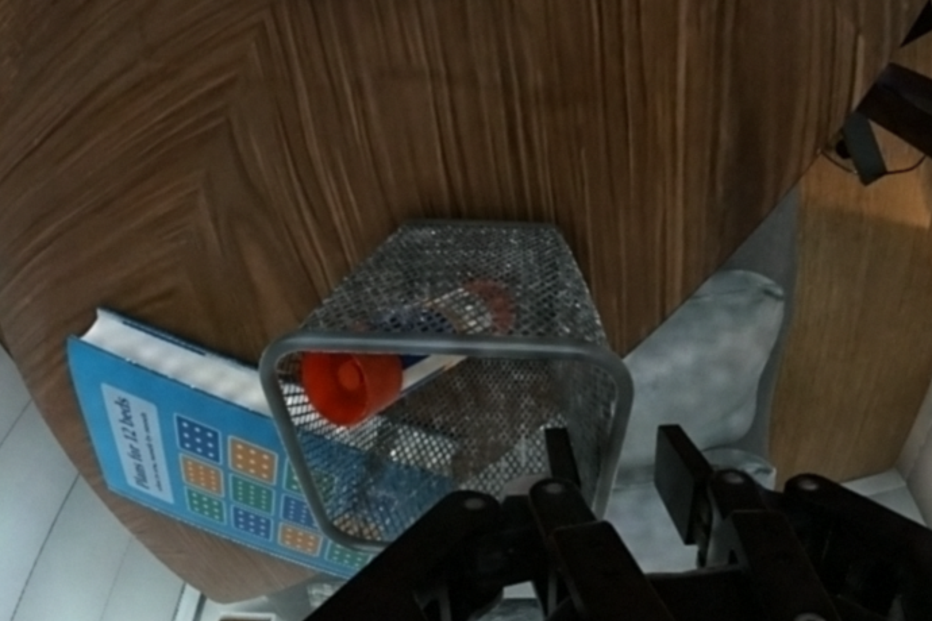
pointing line of jaws within 3.7cm of the grey mesh bin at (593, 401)
Answer:
yes
tool tip to the surface at (368, 191), in tool frame
Round it.
Answer:
9cm to the left, 9cm up, 7cm forward
Which side of the fingers is the surface at (43, 112) on, and how far over? Round it.
Answer:
27cm to the left
How much farther forward along the tool axis is the surface at (43, 112) than the fingertips? Round it.
Answer:
6cm
